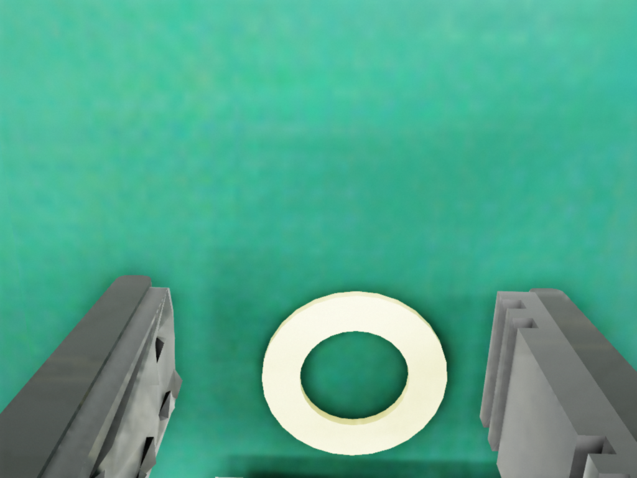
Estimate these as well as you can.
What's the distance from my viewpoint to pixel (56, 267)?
Depth: 8.1 cm.
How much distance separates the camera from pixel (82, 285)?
Roughly 8.2 cm.
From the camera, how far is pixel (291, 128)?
Approximately 7.5 cm.
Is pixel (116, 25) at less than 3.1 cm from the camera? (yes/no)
no
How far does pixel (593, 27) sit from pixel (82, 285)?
Roughly 6.6 cm in a straight line.
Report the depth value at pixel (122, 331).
It's about 6.1 cm away.
